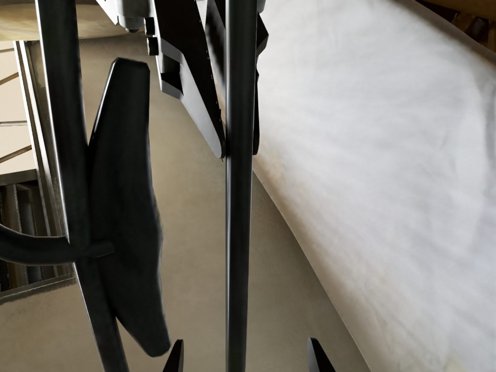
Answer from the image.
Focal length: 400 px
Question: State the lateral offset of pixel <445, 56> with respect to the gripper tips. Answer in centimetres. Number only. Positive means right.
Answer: 17.7

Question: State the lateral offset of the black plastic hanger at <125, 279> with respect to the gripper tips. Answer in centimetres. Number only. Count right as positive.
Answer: -3.2

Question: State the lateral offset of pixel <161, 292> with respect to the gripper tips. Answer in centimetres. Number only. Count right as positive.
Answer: -2.4

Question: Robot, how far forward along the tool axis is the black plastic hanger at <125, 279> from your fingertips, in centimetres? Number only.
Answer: 1.3

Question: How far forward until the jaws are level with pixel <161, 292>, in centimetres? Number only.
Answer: 1.8

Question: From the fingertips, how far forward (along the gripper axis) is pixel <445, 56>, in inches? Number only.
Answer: 10.5

